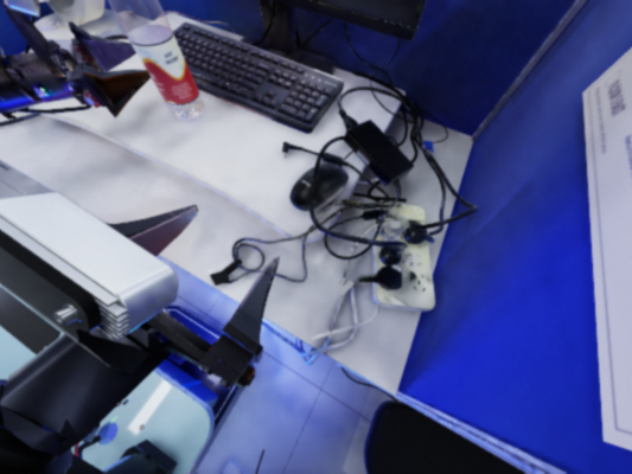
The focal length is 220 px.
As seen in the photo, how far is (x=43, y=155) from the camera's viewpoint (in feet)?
1.56

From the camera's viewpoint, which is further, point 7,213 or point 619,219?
point 619,219

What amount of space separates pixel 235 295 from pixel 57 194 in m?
0.28

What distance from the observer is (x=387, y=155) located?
0.39 metres

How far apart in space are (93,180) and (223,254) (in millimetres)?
318

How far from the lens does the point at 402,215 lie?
1.286 ft

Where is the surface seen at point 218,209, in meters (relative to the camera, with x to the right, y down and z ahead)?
(-0.180, -0.053, 0.426)

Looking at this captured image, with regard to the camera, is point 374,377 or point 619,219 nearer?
point 619,219

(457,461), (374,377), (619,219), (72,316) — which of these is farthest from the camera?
(457,461)

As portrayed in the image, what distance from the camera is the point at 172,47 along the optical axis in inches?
13.90

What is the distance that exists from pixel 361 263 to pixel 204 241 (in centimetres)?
27.8

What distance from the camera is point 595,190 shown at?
0.15 meters

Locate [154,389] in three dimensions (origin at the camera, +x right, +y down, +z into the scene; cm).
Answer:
(-21.7, 20.8, 31.0)

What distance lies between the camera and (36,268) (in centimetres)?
7.6

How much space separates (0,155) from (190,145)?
1.344 ft

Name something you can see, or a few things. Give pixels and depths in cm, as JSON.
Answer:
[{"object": "black cable connector", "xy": [219, 280], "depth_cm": 35.6}, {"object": "plastic bottle", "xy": [167, 65], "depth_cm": 36.2}, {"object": "black keyboard", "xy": [297, 101], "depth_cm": 44.3}, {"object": "black plug", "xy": [423, 236], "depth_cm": 35.5}]

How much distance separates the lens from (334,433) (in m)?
0.84

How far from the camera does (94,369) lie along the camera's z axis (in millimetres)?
124
